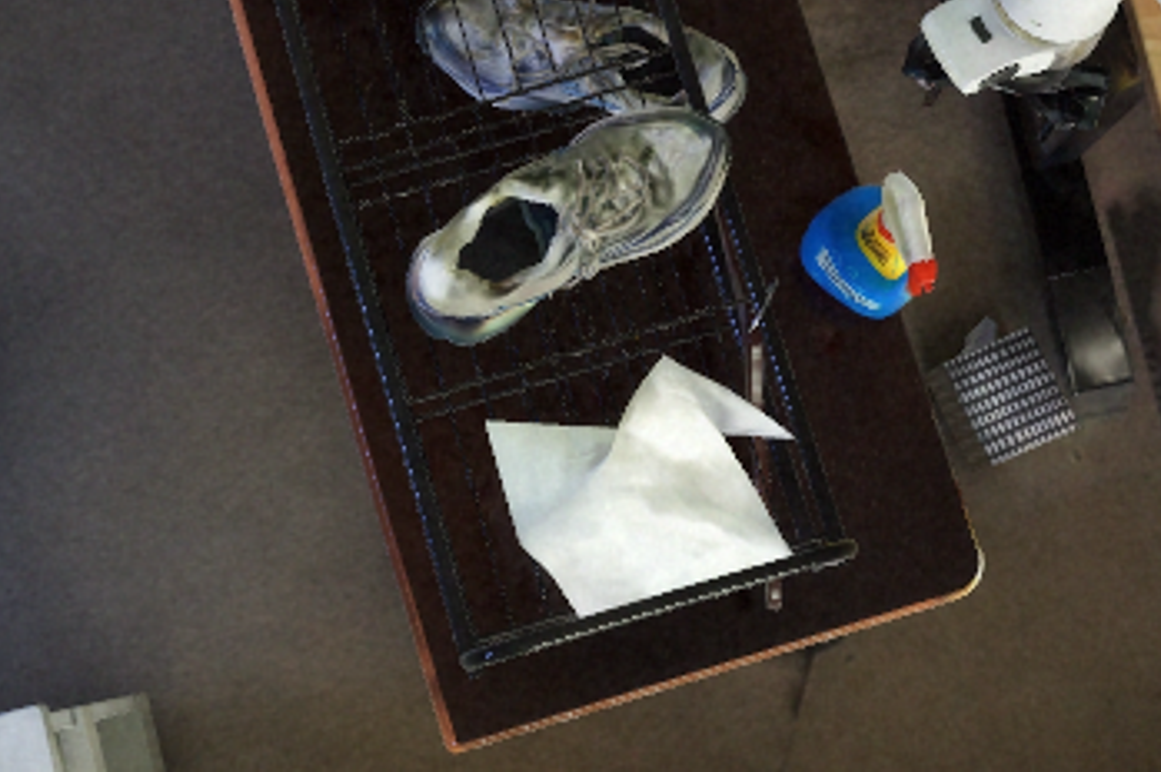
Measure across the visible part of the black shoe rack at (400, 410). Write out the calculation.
Real size ≈ 29.8 cm
Opposite edges: (319, 160), (688, 47)
Size in pixels = √((688 − 319)² + (160 − 47)²) = 386 px
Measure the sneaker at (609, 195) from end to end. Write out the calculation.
Real size ≈ 27.1 cm
Opposite edges: (409, 299), (728, 134)
Size in pixels = √((728 − 409)² + (299 − 134)²) = 359 px
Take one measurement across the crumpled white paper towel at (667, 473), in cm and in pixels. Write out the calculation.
Real size ≈ 22.2 cm
Opposite edges: (513, 519), (794, 436)
Size in pixels = √((794 − 513)² + (519 − 436)²) = 293 px
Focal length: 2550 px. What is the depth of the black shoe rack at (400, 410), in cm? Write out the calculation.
Distance from the camera = focal length × real size / size in pixels = 2550 × 29.8 / 386 = 196.9 cm
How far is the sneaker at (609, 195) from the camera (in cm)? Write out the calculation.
Distance from the camera = focal length × real size / size in pixels = 2550 × 27.1 / 359 = 192.5 cm
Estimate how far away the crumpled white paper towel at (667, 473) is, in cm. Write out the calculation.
Distance from the camera = focal length × real size / size in pixels = 2550 × 22.2 / 293 = 193.2 cm
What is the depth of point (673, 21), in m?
1.98
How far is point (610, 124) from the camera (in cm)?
192.7
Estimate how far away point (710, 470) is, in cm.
188.7
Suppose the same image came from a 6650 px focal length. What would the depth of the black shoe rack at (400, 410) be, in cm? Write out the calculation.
Distance from the camera = focal length × real size / size in pixels = 6650 × 29.8 / 386 = 513.4 cm
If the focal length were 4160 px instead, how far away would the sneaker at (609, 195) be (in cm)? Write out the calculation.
Distance from the camera = focal length × real size / size in pixels = 4160 × 27.1 / 359 = 314.0 cm
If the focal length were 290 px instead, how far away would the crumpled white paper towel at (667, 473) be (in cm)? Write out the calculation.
Distance from the camera = focal length × real size / size in pixels = 290 × 22.2 / 293 = 22.0 cm
